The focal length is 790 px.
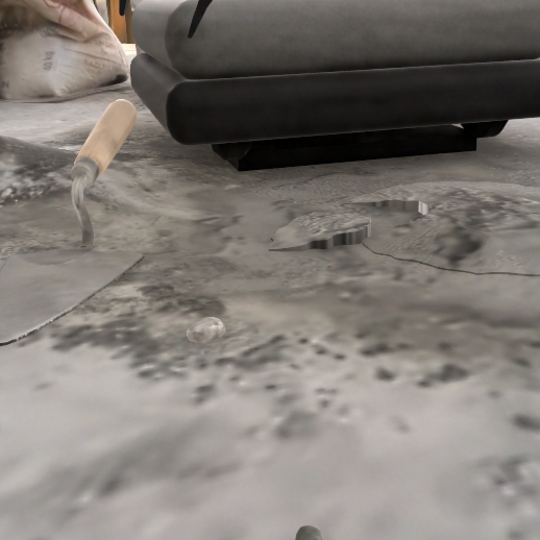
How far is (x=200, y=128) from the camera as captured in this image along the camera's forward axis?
32.76 inches

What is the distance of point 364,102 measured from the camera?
2.846 ft

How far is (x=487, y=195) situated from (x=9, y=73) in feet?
3.719

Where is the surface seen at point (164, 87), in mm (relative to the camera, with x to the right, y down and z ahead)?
(-118, -204, 874)

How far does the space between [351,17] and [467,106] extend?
0.571 ft

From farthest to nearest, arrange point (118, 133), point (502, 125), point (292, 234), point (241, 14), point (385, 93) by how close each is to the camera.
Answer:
point (502, 125) > point (385, 93) > point (241, 14) > point (118, 133) > point (292, 234)

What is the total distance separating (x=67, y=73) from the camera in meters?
1.572

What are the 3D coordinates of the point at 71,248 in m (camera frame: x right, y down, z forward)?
(-0.168, -0.018, 0.670)

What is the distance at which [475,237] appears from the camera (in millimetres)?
639

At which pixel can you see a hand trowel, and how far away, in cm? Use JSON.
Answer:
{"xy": [7, 309], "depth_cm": 54.7}

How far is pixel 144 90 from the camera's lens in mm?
1044

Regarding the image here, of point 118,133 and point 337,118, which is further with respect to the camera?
point 337,118

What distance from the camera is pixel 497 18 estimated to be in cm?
88.3

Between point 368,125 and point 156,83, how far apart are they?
0.255 m

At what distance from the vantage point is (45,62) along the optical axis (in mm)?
1557

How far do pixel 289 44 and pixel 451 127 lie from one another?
12.25 inches

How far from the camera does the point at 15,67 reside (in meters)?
1.558

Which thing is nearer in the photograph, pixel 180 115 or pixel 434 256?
pixel 434 256
